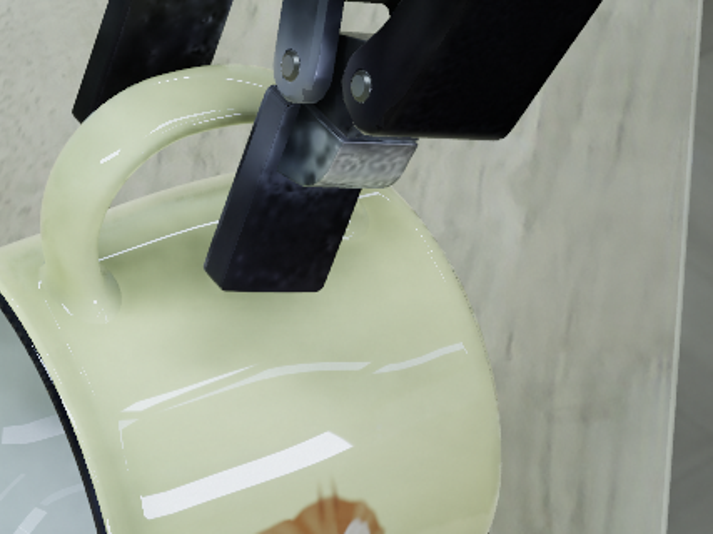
- the point at 283,429 camera range (cm): 53
- the point at 338,35 distance from lens (cm): 49
- farther item, the point at 513,516 vs the point at 299,488: point at 513,516
- sensor-to-point at 122,399 distance (cm): 52
